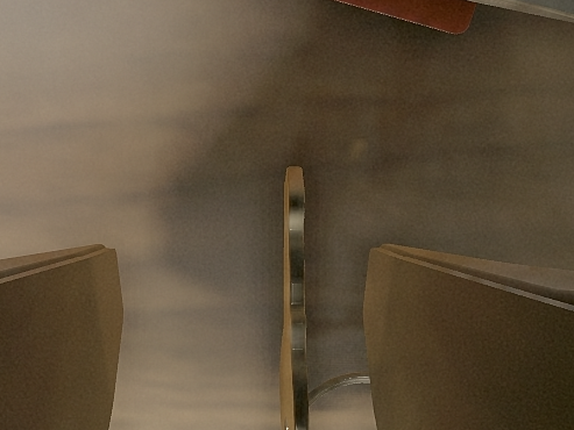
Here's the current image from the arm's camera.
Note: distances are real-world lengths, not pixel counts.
Q: Measure the spot at column 493, row 181 to the spot at column 347, row 380, straight line. Write numbers in words.
A: Three centimetres.
Q: The spot at column 495, row 201 to the key @ column 293, row 394, how far? Write numbers in words.
A: Four centimetres.
Q: What's the range from the camera to the spot at column 347, row 380? Write numbers in words.
A: Thirteen centimetres.
Q: From the viewpoint of this shot, is the key @ column 293, row 394 under 7 centimetres away? Answer yes or no.
A: No.
Q: The spot at column 401, row 316 is how far from the camera? Write numbers in words.
A: Ten centimetres.
Q: Length of the straight line joining the spot at column 316, row 134 and the spot at column 254, row 395? Write numbers in words.
A: Four centimetres.
